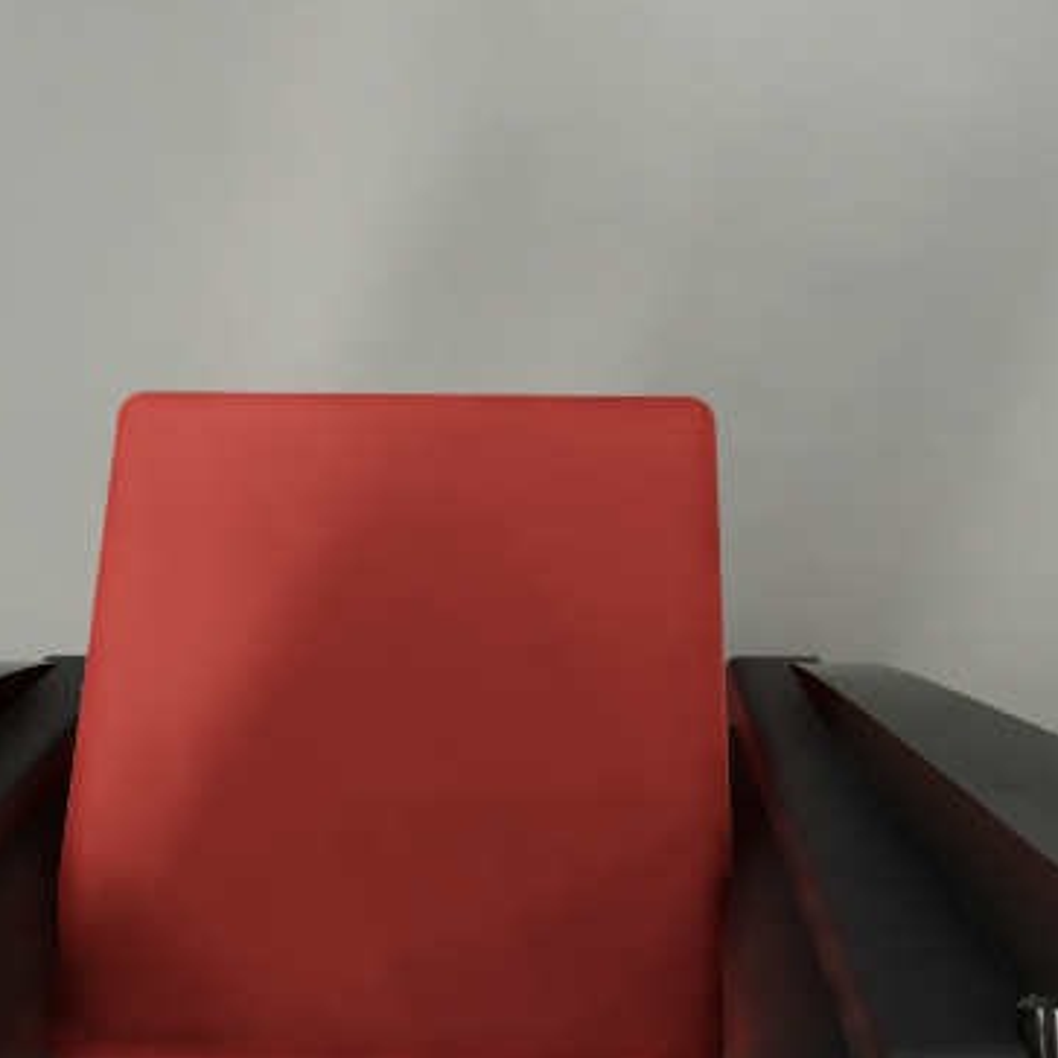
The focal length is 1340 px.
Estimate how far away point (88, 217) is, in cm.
18.2
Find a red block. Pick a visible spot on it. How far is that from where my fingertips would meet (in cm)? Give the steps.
Where the fingertips would meet: at (433, 793), depth ≈ 9.8 cm
Red block: at (394, 654), depth ≈ 7.7 cm
Ahead = object depth - fingertip depth = 7.7 - 9.8 = -2.1 cm
Right of the fingertips ≈ 0.0 cm
Down from the fingertips ≈ -1.5 cm
Distance = √(ahead² + right² + down²) = √((-2.1)² + 0.0² + (-1.5)²) = 2.6 cm
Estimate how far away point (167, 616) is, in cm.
7.8
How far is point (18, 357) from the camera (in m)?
0.17
